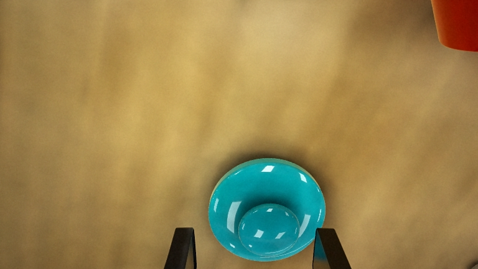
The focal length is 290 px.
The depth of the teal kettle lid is 12.6 cm.
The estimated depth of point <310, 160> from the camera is 14.2 cm.
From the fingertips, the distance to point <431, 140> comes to 9.5 cm.
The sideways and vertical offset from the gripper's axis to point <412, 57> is 6.7 cm to the right and 7.1 cm up.
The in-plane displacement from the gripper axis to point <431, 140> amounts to 8.4 cm to the right and 3.4 cm up.
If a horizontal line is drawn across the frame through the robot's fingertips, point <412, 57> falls above it.
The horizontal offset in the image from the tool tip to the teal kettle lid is 0.7 cm to the right.
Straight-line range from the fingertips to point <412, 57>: 10.2 cm.
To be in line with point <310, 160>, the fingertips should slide 2.9 cm to the right.
